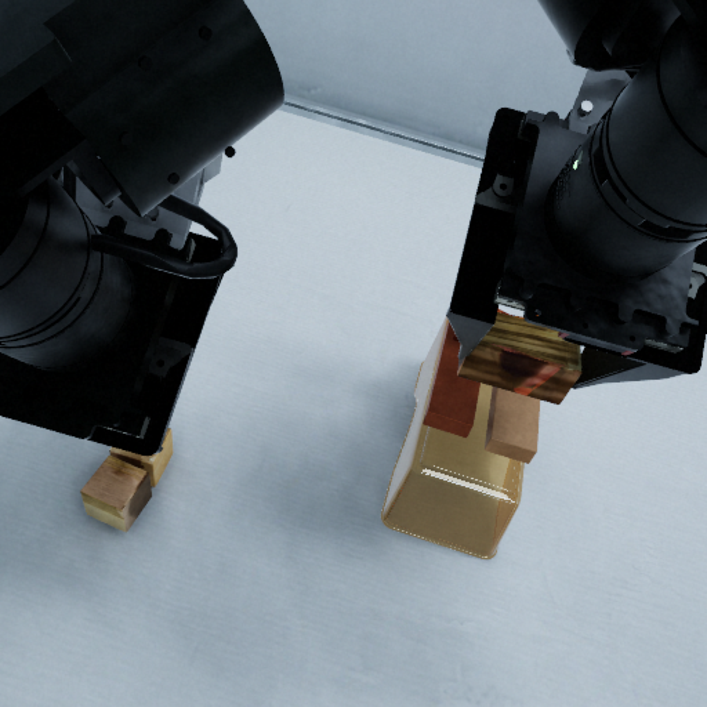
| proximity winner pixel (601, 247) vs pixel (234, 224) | Pixel (601, 247) |
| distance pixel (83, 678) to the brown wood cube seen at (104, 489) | 10.1 centimeters |
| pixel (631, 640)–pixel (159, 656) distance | 28.7 centimeters |
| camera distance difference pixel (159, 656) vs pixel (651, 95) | 17.7 centimeters |
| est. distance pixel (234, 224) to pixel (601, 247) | 44.0 centimeters |
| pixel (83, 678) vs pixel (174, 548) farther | Pixel (174, 548) |
